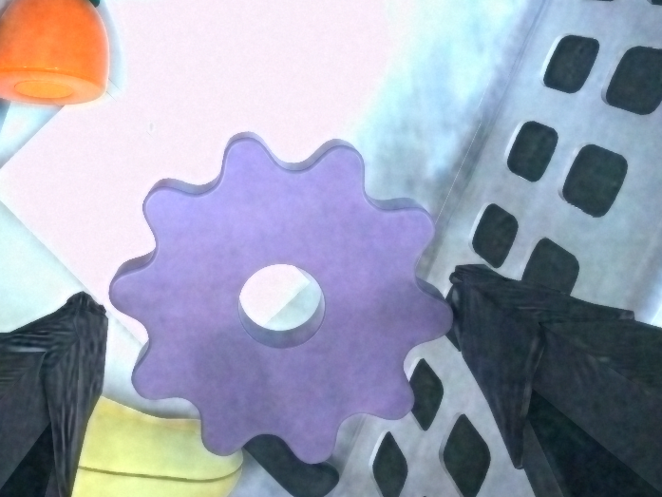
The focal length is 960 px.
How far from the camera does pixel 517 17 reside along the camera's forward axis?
290mm

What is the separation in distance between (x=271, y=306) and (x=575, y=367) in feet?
0.623

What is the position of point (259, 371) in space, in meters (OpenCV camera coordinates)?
(-0.011, 0.019, 0.150)

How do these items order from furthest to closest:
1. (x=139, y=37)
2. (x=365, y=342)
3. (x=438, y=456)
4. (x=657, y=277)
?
(x=139, y=37) > (x=438, y=456) > (x=657, y=277) > (x=365, y=342)

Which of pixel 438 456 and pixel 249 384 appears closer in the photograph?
pixel 249 384

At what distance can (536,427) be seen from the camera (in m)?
0.131

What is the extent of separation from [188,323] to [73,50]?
131 mm

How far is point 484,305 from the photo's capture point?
0.135 metres

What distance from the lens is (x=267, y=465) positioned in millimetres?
303

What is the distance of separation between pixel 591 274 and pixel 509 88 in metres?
0.089

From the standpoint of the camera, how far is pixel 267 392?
151 mm

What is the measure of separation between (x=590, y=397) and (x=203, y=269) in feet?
0.197

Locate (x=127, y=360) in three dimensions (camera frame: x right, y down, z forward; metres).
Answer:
(-0.065, 0.036, 0.305)

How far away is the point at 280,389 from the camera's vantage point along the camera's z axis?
0.495 ft

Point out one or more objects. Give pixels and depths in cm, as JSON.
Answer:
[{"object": "toy carrot stump", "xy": [59, 58], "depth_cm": 24.9}, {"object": "purple toy gear", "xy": [305, 411], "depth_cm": 15.2}]

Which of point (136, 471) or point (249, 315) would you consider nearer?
point (136, 471)

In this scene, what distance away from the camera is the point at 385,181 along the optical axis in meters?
0.298

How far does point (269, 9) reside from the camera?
283mm
